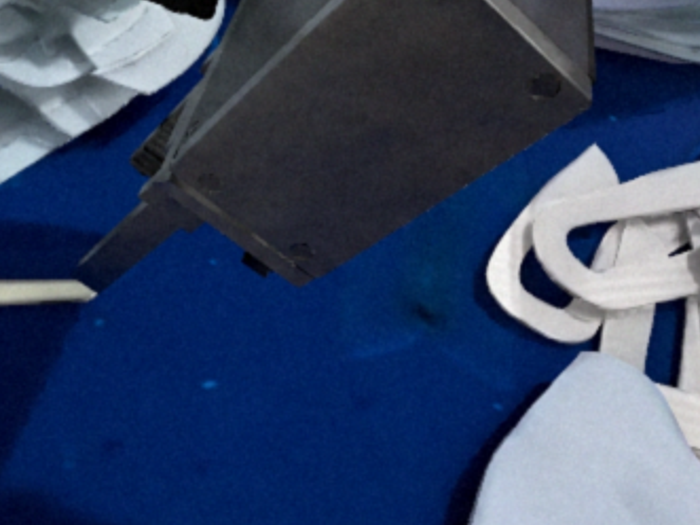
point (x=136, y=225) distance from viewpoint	25 cm
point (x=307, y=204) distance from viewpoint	17 cm
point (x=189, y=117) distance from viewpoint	19 cm
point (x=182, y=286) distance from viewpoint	36 cm
